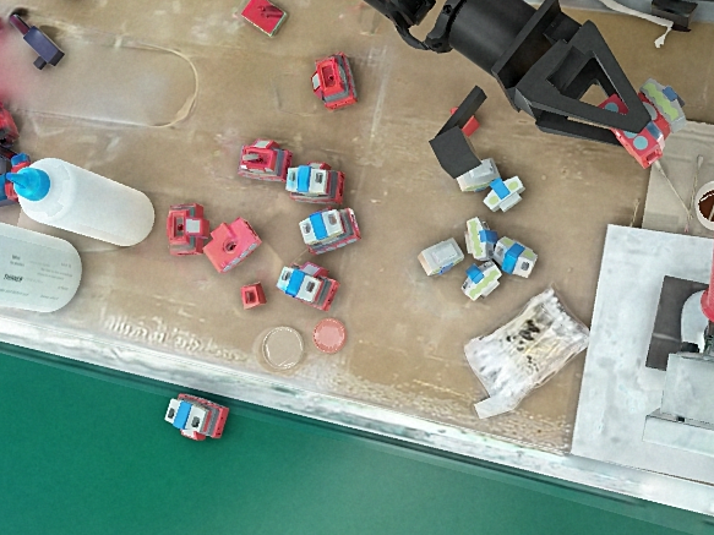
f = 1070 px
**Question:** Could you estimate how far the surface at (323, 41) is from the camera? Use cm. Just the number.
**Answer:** 104.4

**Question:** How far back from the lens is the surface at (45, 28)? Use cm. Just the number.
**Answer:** 114.2

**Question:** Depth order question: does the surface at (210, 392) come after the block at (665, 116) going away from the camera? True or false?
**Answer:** True

